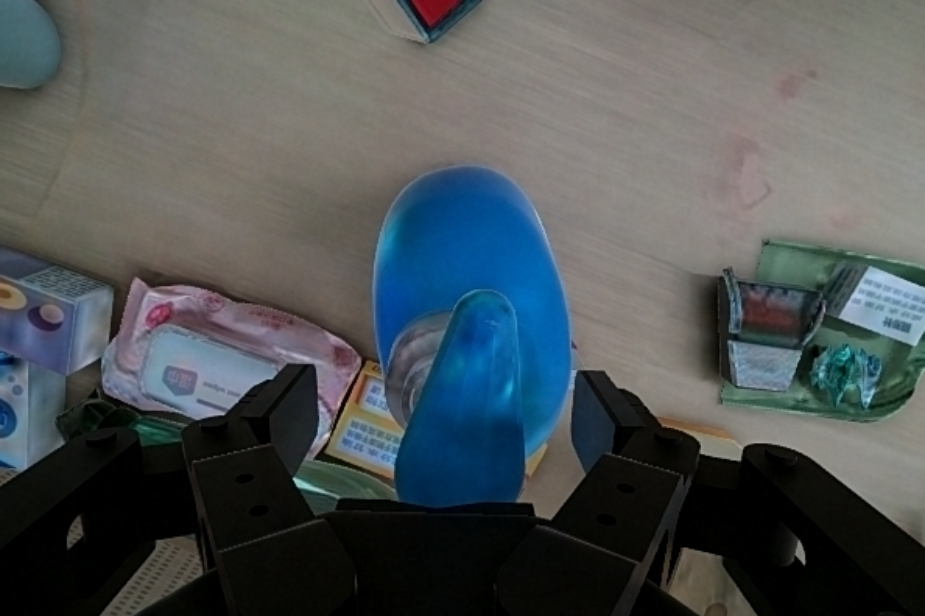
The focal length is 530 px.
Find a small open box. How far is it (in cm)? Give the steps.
Location: (754, 311)
Edges: (745, 388), (774, 283)
Size in the image = sqrt((774 - 745)^2 + (388 - 283)^2) = 109 px
True size ≈ 7.3 cm
Depth = focal length * true size / size in the image = 530 * 7.3 / 109 = 35.5 cm
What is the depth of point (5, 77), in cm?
31.5
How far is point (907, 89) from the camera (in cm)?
33.9
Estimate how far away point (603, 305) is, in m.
0.383
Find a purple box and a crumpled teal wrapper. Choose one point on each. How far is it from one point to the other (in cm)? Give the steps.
Purple box: pixel (42, 315), depth ≈ 34.5 cm
Crumpled teal wrapper: pixel (838, 363), depth ≈ 36.8 cm
Gap in the image plane ≈ 53.3 cm
Depth gap = 36.8 - 34.5 = 2.3 cm
Distance = sqrt(gap in the image plane^2 + depth gap^2) = sqrt(53.3^2 + 2.3^2) = 53.3 cm
